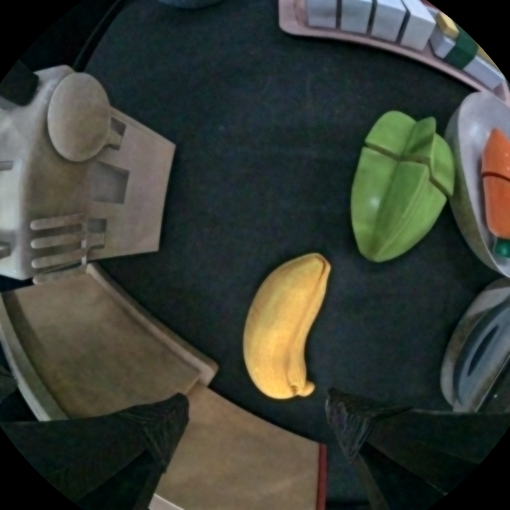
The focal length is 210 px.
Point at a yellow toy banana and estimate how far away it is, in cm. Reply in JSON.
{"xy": [272, 306], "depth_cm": 9.1}
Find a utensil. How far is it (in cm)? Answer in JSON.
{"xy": [96, 239], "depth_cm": 7.7}
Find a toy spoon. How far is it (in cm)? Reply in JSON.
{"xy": [82, 116], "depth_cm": 3.8}
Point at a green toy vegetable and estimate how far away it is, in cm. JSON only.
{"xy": [383, 203], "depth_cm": 7.6}
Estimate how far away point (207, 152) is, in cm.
12.5
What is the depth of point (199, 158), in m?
0.126
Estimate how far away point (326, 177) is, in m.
0.109
